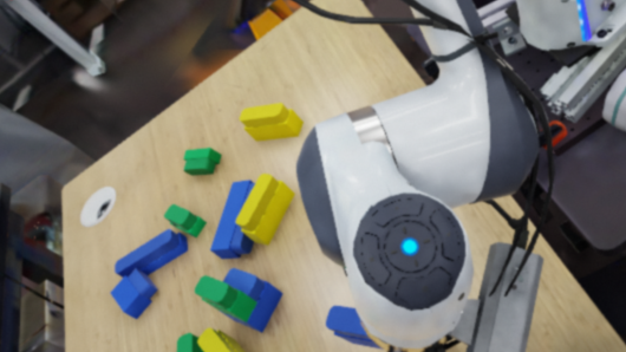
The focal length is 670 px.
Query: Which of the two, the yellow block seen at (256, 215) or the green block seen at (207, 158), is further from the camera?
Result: Looks like the green block.
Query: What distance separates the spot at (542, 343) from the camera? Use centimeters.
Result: Roughly 73.0 cm.
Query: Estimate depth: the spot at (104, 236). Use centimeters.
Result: Around 129.4 cm.
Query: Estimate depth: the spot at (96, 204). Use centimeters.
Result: 136.8 cm or so.
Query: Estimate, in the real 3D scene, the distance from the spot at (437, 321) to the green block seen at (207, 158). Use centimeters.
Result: Around 82.8 cm.
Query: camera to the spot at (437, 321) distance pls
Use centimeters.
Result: It's about 43.6 cm away.
